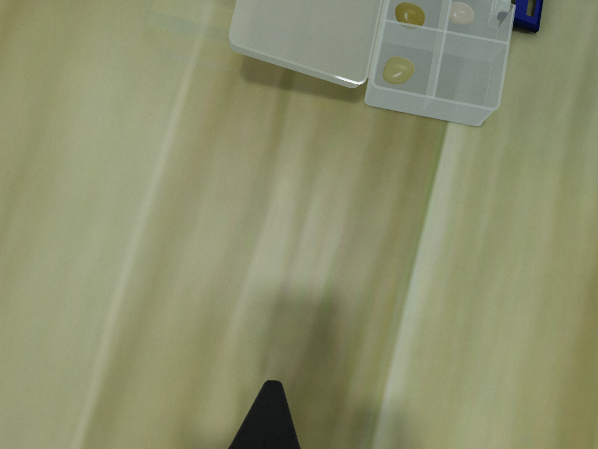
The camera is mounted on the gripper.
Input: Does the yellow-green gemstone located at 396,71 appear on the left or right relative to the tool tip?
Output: Right.
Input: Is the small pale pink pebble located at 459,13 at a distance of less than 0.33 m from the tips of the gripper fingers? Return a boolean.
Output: True
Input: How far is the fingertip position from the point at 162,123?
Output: That's about 0.157 m.
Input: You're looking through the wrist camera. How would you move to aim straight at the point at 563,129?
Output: Shift 0.145 m right and 0.046 m up.
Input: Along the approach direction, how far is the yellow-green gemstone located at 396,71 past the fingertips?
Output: It's 0.140 m.
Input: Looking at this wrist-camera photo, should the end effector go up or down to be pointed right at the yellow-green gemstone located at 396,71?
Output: Needs to go up.
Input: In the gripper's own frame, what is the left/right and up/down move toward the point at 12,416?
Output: It needs 0.132 m left and 0.075 m down.
